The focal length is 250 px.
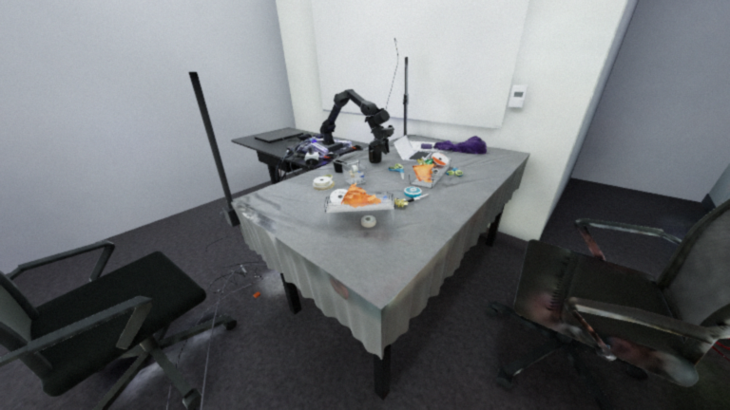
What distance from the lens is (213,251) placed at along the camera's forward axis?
2000mm

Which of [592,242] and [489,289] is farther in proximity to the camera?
[489,289]

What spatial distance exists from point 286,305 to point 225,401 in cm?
51.5

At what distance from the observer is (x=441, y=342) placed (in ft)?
4.214

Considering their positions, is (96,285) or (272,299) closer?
(96,285)

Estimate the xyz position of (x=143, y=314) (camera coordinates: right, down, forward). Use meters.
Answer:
(-0.764, 0.378, 0.867)

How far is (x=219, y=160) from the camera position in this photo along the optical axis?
3.440 ft

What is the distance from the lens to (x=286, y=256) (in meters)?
0.937

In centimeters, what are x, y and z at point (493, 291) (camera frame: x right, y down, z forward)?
(79.2, 53.5, 155.0)

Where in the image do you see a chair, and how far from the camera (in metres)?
(92, 313), 0.965 metres

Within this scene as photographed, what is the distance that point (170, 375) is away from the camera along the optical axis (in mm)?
1091

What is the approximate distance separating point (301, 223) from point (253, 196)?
38.0 centimetres

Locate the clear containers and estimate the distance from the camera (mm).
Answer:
(335, 207), 893 mm

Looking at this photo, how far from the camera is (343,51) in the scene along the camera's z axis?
2.291m

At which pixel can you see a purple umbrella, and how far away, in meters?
[472, 147], 1.618 meters

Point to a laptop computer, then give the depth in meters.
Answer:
(284, 133), 2.254 meters

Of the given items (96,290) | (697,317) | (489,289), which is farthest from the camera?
(489,289)

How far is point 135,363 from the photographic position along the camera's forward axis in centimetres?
112.1

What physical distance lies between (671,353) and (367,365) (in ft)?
3.472

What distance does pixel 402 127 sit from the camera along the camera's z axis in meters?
2.172

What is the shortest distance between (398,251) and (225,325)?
113.8cm

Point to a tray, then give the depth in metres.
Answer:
(434, 179), 1.200 metres
